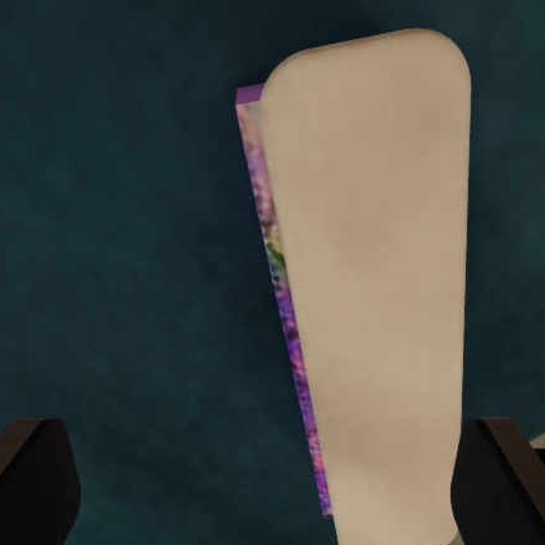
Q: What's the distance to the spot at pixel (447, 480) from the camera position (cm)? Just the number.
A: 18
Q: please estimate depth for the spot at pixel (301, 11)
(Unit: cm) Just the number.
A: 18
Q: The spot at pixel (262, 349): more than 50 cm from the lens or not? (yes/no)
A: No.
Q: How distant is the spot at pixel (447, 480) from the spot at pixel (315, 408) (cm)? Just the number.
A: 6
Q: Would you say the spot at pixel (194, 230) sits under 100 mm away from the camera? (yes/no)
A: No.
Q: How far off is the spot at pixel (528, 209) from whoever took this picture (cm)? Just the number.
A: 21
